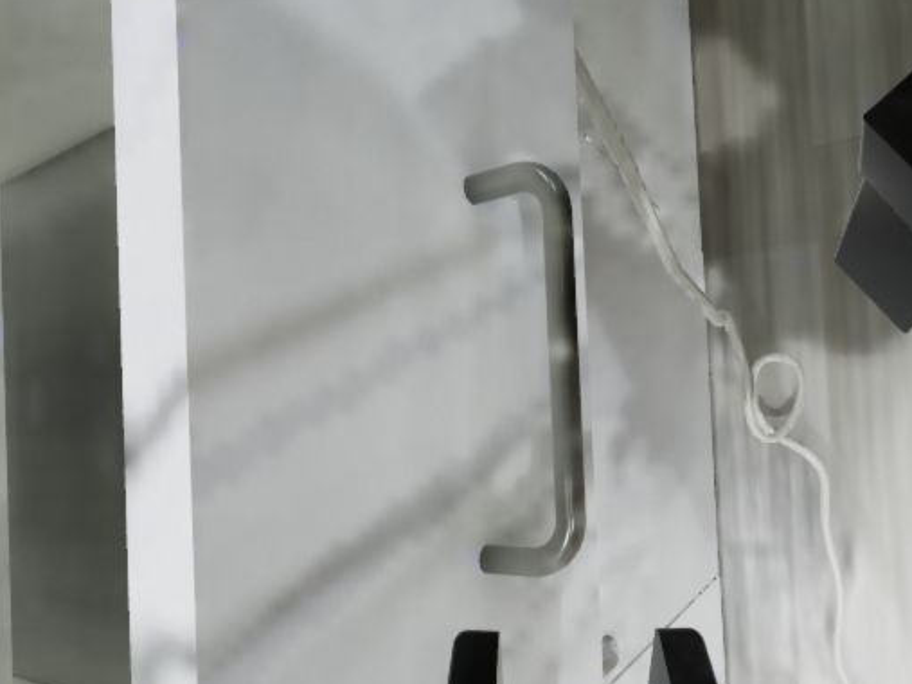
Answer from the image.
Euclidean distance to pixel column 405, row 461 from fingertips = 0.062 meters
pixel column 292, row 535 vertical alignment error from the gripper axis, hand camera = Up: 0.010 meters
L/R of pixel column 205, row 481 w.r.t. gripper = Left
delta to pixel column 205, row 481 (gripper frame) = Left: 0.059 meters, up: 0.027 meters, forward: 0.014 meters
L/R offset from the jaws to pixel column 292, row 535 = Left: 0.051 meters
